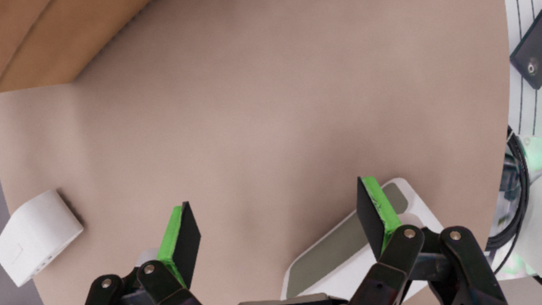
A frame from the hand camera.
[request] Required end-effector translation to pixel column 520, row 123? Round it.
[reply] To get to pixel column 520, row 123: 0.37 meters to the right, 0.00 meters up and 0.17 meters forward.
[request] How far up or down in the gripper frame must the TCP shift to be aligned with pixel column 98, row 2? Round it.
[reply] 0.10 meters up.
[request] How far do the fingertips need to slide left or right to match up with pixel column 161, row 25? Round it.
[reply] 0.09 meters to the left, more or less.
[request] left or right to line up w/ pixel column 98, row 2?
[reply] Left, judging by the image.
[request] How much up or down, in tool terms, separates the jaws' aim from pixel column 161, row 25? Round it.
[reply] Roughly 0.07 meters up.
[request] What is the depth gap between the gripper fingertips and pixel column 98, row 2, along the approach direction only? Round it.
[reply] About 0.09 meters.
[request] What is the distance between the camera and pixel column 161, row 25? Round it.
[reply] Maybe 0.25 meters.
